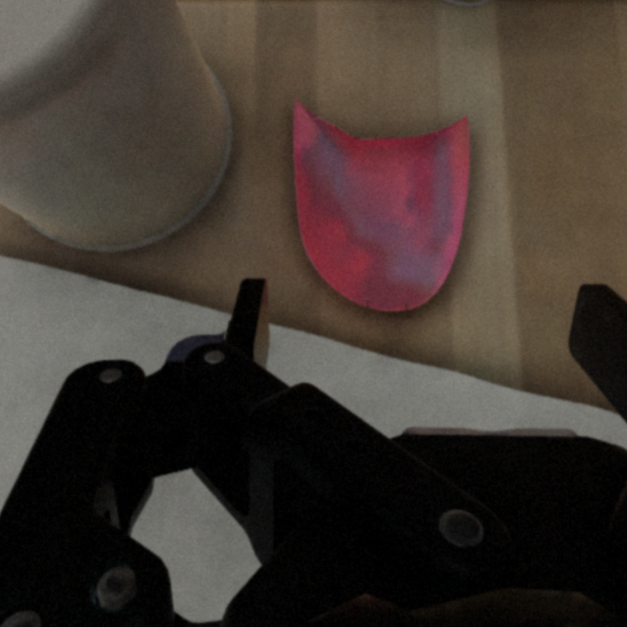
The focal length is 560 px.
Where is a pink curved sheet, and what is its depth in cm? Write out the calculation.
Position in the image: (359, 203)
Endpoints: (296, 198), (464, 218)
Size in pixels = √((464 - 296)² + (218 - 198)²) = 169 px
Actual size ≈ 6.7 cm
Distance = focal length · actual size / size in pixels = 560 · 6.7 / 169 = 22.2 cm
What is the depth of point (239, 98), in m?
0.238
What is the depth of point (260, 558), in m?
0.100
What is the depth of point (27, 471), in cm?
8.1
